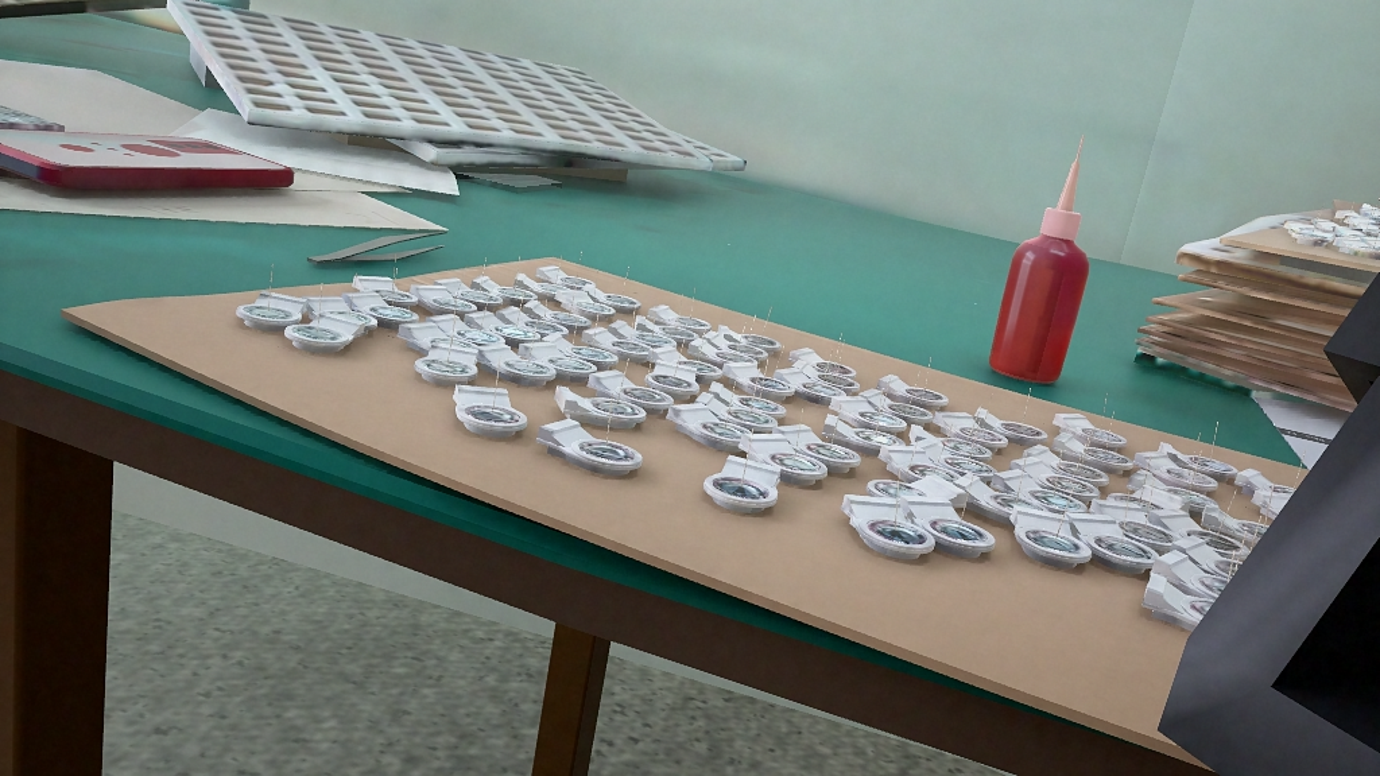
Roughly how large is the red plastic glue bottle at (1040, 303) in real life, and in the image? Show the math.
Physical span ≈ 7.4 cm
Opposite edges: (1022, 379), (1057, 238)
Apparent span = √((1057 - 1022)² + (379 - 238)²) = 145 px
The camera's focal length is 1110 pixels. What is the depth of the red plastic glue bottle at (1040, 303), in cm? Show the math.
Depth = focal length × physical span / apparent span = 1110 × 7.4 / 145 = 56.6 cm
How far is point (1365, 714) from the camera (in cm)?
7.6
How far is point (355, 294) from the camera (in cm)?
43.0
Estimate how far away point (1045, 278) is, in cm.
56.3
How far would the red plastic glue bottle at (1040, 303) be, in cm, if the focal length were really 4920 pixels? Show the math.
Depth = focal length × physical span / apparent span = 4920 × 7.4 / 145 = 251.1 cm
